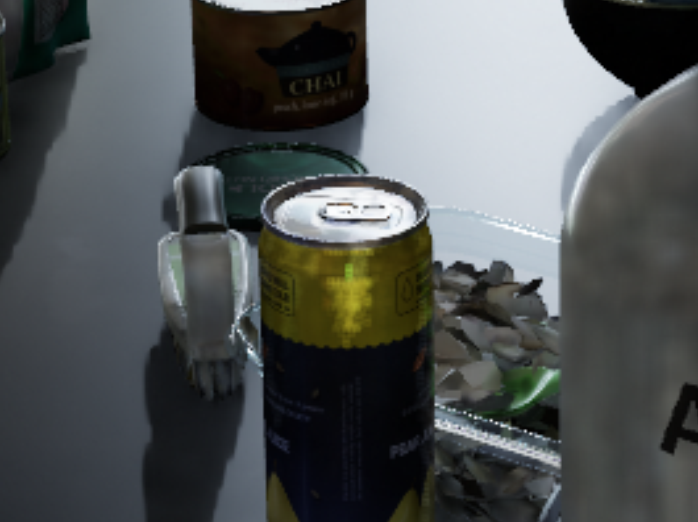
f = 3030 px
What's the range from the camera to point [43, 409]? Give it in metres. A rough figure will do. Digits only.
1.2

For this image, determine the depth of point [93, 72]. Give it in metres. A rough figure will do. Digits only.
1.5

Compare the depth of the white scrub brush at [193, 283] and point [493, 206]; which is closer to the camera?
white scrub brush at [193, 283]

What's farther from the viewpoint: point [520, 175] or point [96, 417]?
point [520, 175]

Compute the depth of point [53, 257] in camera coordinates. Give it in metres. A rough figure will do. Digits only.
1.3

quick q: point [293, 75] under 0.6 metres from the cam?
no

In three-dimensional space, how far apart are point [43, 409] and point [93, 72]? Give it in metres. A rough figure will do. Digits only.
0.4

